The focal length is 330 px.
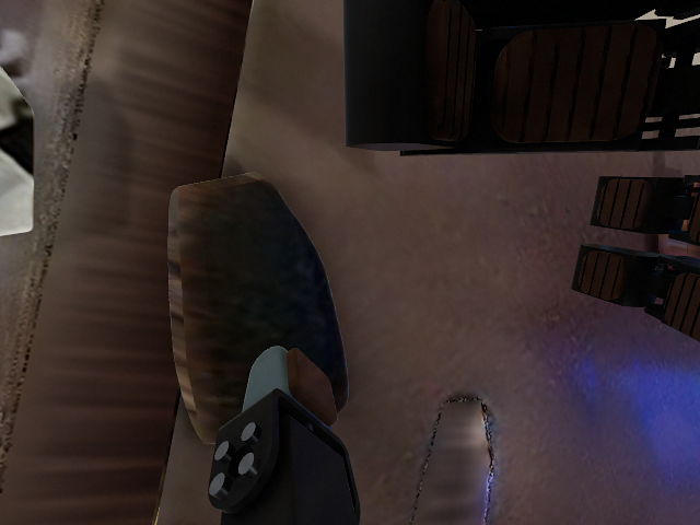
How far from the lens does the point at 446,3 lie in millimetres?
42

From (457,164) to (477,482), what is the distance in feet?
0.73

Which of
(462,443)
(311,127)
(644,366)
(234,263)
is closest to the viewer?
(234,263)

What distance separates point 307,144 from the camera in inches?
7.59

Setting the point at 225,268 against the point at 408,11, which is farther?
the point at 225,268

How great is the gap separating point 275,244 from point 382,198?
8.4cm

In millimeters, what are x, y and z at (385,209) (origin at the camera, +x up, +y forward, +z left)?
(33, 211, -22)

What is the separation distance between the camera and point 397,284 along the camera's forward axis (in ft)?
0.70

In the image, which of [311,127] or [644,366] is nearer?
[311,127]

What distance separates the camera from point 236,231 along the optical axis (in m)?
0.15

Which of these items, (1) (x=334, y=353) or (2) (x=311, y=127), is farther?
(2) (x=311, y=127)

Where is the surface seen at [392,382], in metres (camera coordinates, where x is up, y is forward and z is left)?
(-0.076, 0.213, -0.027)

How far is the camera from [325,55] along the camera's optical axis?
19.6cm

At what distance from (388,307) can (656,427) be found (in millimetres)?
304

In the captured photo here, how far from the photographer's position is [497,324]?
243 millimetres

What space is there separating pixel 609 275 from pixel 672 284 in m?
0.02

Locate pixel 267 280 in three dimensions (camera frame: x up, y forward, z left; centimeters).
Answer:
(-0.8, 15.2, 3.7)

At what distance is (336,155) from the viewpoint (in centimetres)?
19.9

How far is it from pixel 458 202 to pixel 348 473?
0.620 ft

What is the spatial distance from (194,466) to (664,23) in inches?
9.00

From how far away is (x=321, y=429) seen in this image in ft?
0.28

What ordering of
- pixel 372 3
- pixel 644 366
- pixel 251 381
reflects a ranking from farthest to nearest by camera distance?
pixel 644 366 > pixel 251 381 > pixel 372 3

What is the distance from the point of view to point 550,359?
26.2cm
